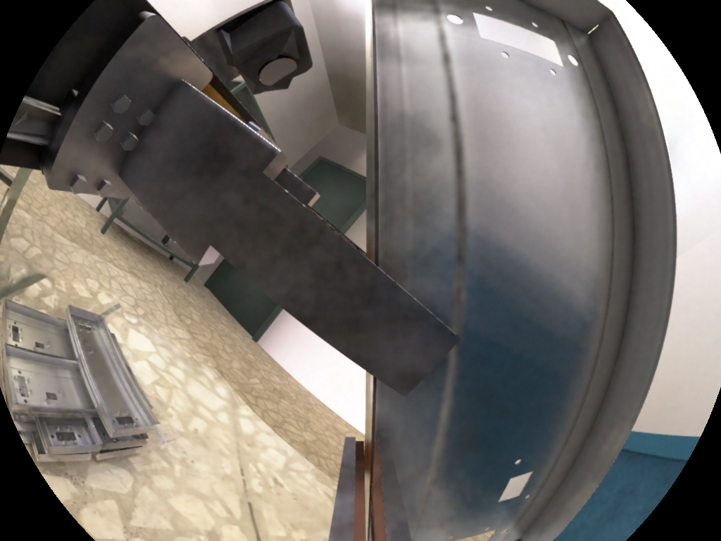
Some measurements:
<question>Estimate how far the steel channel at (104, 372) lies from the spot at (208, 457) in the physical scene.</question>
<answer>The 3D distance between the spot at (208, 457) and the steel channel at (104, 372) comes to 42.1cm.</answer>
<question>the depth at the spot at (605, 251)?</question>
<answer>Looking through the camera, the spot at (605, 251) is about 7.9cm away.</answer>
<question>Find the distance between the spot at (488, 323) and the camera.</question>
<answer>Judging by eye, the spot at (488, 323) is 8.1cm from the camera.</answer>
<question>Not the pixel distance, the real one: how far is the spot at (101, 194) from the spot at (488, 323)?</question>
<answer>The direct distance between the spot at (101, 194) and the spot at (488, 323) works out to 11.6cm.</answer>
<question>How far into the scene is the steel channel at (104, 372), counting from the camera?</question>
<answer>The steel channel at (104, 372) has a depth from the camera of 36.5cm.</answer>
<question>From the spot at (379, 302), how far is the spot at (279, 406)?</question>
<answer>The vector from the spot at (379, 302) to the spot at (279, 406) has a length of 161.9cm.</answer>
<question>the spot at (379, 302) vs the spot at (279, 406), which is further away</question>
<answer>Of the spot at (379, 302) and the spot at (279, 406), the more distant from the viewpoint is the spot at (279, 406).</answer>
